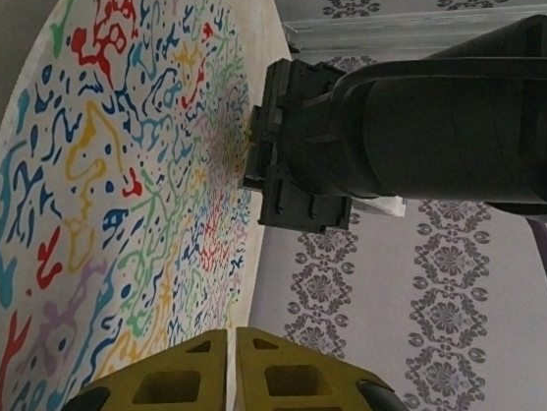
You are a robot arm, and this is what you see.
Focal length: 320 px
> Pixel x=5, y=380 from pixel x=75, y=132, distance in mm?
Approximately 57 millimeters.
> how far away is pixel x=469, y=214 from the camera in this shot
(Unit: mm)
Approximately 394 millimeters.
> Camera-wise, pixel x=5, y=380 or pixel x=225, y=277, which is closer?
Pixel x=5, y=380.
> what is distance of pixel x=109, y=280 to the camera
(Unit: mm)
Approximately 105 millimeters.
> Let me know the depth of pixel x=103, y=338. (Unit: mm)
Approximately 106 millimeters.
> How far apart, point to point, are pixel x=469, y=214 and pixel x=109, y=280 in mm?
Approximately 395 millimeters.
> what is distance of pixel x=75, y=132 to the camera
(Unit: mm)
Approximately 79 millimeters.
